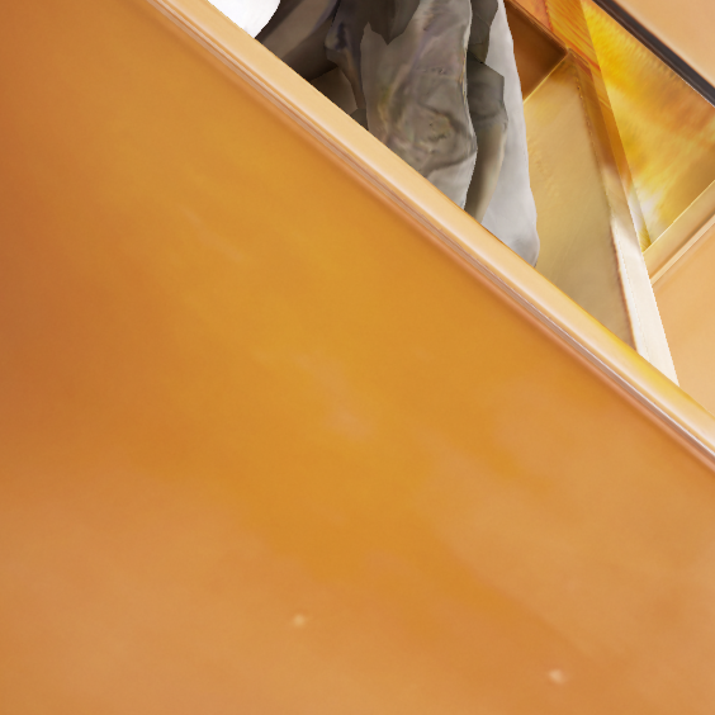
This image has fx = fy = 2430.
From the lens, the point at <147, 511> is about 0.383 m away.
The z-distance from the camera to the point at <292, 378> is 0.373 m.
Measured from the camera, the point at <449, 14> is 0.527 m away.
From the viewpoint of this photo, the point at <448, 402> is 0.375 m away.
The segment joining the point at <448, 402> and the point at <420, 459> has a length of 0.011 m.
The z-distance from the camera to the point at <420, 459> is 0.379 m.
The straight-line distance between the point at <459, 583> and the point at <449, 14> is 0.178 m.
